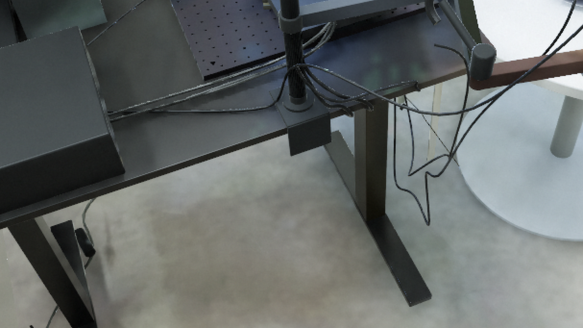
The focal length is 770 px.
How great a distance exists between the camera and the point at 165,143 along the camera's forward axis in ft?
4.180

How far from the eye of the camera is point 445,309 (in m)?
2.005

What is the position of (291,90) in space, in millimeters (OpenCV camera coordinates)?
(0, -119, 1257)

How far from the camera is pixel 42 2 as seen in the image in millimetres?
1413

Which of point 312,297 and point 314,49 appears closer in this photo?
point 314,49

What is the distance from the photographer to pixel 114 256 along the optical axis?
218.3 cm

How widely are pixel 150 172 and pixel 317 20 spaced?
361 millimetres

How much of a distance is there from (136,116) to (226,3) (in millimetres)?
302

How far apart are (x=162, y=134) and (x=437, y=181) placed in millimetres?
1170

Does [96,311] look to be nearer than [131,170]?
No

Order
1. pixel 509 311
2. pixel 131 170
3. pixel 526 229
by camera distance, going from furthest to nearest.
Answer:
pixel 526 229 → pixel 509 311 → pixel 131 170

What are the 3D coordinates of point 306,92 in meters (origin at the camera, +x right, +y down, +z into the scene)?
(0.026, -0.119, 1.292)

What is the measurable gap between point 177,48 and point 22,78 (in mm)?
290

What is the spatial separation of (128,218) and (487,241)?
1028mm

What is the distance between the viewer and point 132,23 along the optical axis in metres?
1.467

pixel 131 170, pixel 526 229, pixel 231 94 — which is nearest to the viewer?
pixel 131 170

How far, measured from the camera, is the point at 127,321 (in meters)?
2.052

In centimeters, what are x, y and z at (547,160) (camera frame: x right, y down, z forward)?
(74.4, -1.1, 223.9)

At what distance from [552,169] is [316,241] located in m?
0.712

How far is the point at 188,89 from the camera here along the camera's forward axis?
51.49 inches

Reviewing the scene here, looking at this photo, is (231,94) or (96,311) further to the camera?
(96,311)

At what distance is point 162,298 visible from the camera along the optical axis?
6.848 feet

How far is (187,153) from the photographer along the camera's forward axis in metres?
1.258
